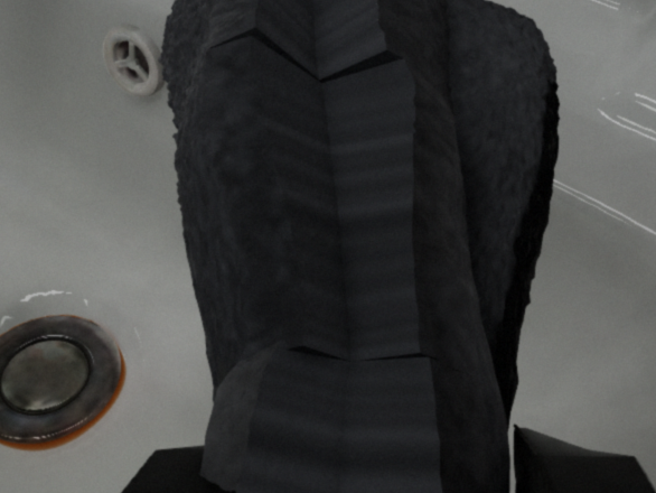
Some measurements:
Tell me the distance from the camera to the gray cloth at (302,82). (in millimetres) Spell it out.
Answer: one hundred fifty-five millimetres
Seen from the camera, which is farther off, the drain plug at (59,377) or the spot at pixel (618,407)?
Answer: the drain plug at (59,377)
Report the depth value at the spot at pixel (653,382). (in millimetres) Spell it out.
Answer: three hundred one millimetres
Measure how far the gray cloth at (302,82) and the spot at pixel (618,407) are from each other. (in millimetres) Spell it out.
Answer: one hundred ninety-nine millimetres
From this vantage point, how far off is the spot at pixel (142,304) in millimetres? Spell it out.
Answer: four hundred forty-four millimetres
